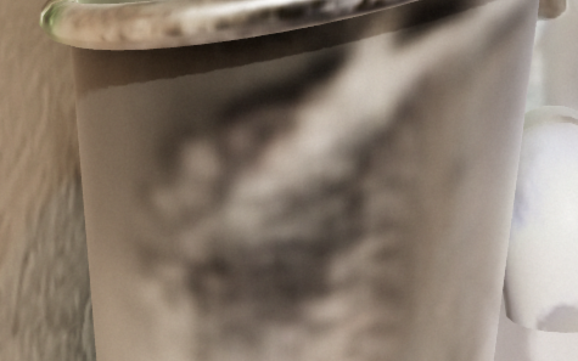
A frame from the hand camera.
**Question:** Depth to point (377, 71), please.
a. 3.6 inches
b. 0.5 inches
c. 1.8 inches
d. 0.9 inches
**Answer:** a. 3.6 inches

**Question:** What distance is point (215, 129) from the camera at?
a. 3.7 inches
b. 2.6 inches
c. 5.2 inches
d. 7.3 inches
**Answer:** a. 3.7 inches

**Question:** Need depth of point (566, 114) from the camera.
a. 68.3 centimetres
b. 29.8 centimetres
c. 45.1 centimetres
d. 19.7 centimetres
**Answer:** d. 19.7 centimetres

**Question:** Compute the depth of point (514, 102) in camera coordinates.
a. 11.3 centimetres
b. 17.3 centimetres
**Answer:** a. 11.3 centimetres

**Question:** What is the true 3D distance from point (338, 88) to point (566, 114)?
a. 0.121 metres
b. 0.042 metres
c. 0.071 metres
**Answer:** a. 0.121 metres

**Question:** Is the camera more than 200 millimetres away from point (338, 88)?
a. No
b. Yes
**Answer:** a. No

